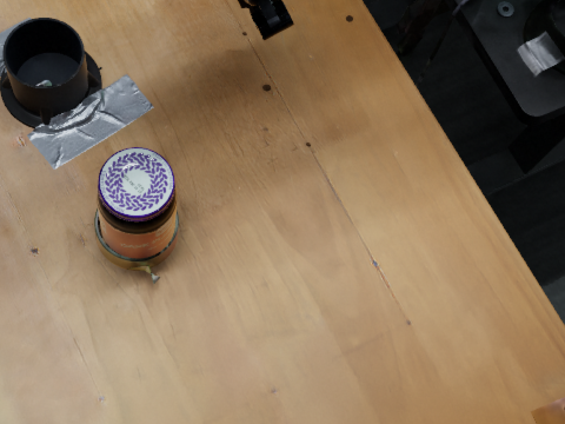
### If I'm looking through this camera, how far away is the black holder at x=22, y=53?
The camera is 88.8cm from the black holder at x=22, y=53.

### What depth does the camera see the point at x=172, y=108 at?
91.5cm or so.

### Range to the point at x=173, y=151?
Roughly 89.8cm from the viewpoint.

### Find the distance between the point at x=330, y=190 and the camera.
Somewhere near 90.8cm.

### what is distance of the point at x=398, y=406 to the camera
About 83.8cm from the camera.

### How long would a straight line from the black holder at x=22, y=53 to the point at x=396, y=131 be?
Somewhere around 40.1cm.

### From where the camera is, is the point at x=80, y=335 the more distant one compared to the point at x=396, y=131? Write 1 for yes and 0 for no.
0

